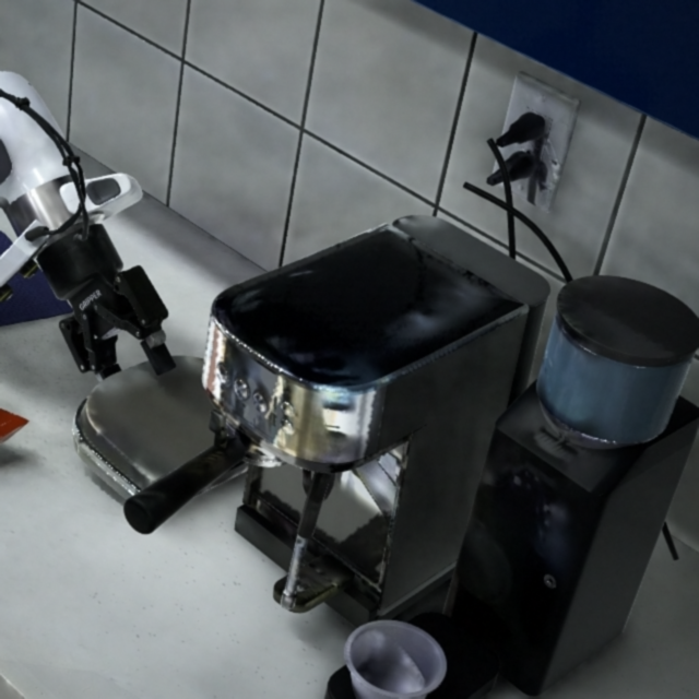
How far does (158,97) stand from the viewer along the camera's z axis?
181.8 cm

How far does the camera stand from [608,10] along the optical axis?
3.017 ft

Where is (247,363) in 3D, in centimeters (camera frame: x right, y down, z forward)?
(-7.9, 1.1, 113.0)

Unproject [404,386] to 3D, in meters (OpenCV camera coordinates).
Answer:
(0.043, 0.029, 1.144)

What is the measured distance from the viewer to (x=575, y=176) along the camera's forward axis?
1429mm

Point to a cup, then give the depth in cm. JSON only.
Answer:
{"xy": [387, 661], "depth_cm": 124.9}

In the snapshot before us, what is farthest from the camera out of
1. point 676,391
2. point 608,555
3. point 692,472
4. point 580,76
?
point 692,472

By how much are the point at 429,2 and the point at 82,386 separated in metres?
0.69

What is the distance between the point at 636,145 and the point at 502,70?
0.16m

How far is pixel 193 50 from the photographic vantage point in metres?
1.75

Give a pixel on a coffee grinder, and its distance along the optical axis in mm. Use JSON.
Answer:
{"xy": [572, 440], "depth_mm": 1172}

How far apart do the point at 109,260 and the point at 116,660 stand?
0.41 m

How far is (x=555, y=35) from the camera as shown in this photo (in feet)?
3.12

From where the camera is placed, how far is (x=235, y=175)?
69.63 inches

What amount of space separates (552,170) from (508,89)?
3.67 inches

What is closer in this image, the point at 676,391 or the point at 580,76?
the point at 580,76

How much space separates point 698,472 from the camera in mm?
1446

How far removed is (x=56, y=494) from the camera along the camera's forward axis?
1.40 m

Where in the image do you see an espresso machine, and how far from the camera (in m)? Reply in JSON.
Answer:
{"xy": [375, 370], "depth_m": 1.122}

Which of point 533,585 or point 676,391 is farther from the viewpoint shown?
point 533,585
